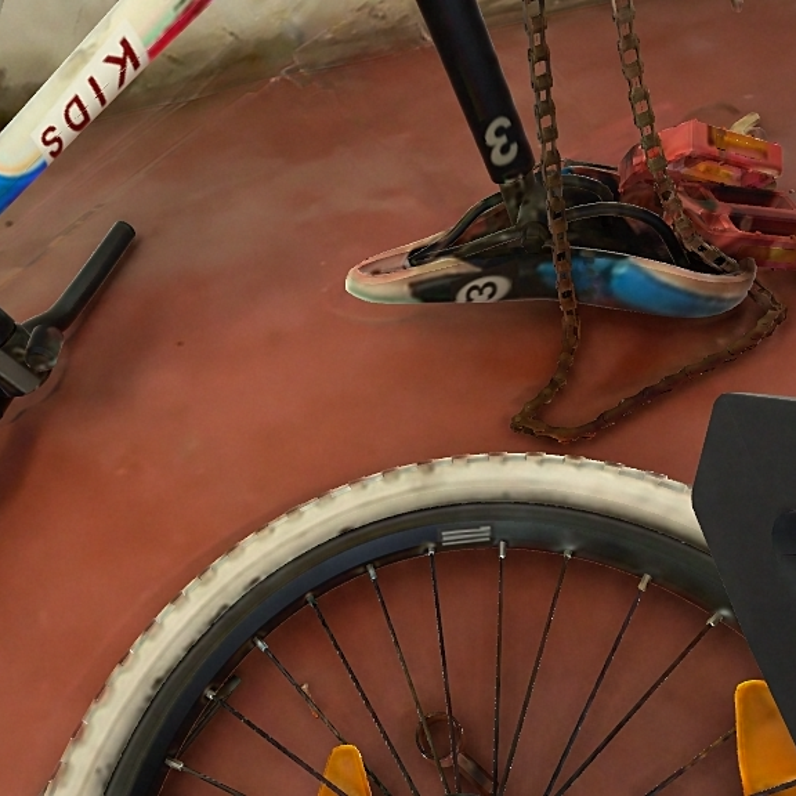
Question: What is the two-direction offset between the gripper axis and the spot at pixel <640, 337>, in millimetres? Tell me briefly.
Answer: Shift 200 mm to the right and 121 mm down.

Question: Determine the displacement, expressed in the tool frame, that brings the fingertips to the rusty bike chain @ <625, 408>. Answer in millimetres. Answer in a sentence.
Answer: Shift 174 mm to the right, 142 mm down and 295 mm forward.

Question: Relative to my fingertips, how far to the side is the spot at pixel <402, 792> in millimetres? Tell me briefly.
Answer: Close to 43 mm to the right.

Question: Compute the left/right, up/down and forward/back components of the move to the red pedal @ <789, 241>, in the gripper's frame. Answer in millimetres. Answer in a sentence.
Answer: The gripper should go 267 mm to the right, 60 mm down and 338 mm forward.

